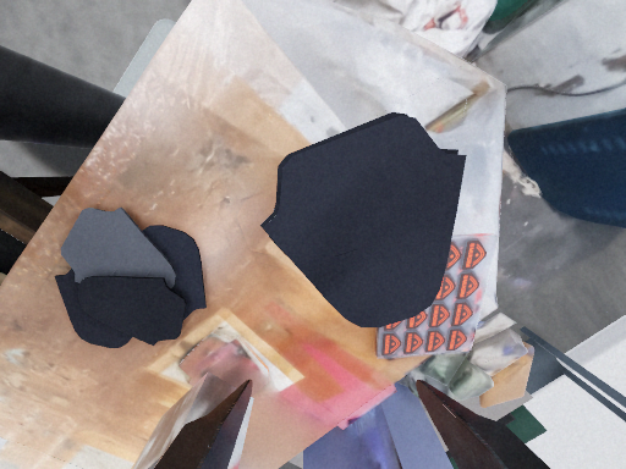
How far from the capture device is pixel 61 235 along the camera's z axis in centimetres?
22.9

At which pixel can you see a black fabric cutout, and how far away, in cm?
(82, 327), 26.2 cm

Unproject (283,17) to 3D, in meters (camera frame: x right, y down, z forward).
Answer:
(-0.045, -0.328, 0.308)

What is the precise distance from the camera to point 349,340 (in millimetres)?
291

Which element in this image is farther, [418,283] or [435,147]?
[418,283]

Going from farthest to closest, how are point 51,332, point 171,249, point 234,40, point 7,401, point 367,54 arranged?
point 367,54
point 7,401
point 51,332
point 171,249
point 234,40

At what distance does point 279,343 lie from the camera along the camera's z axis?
11.31 inches

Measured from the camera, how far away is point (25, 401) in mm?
298

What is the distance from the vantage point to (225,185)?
221mm

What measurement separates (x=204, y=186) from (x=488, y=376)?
58.9 centimetres

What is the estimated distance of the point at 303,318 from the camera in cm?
27.6

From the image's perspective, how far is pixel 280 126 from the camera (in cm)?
20.6

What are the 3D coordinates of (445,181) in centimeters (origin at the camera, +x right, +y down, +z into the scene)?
(7.1, -2.9, 10.9)

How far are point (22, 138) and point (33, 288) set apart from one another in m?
0.246

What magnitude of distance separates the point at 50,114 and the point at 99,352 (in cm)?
36.6

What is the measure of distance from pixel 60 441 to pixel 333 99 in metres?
0.908

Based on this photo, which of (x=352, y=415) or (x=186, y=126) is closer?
(x=186, y=126)

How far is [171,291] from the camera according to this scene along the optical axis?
0.242 meters
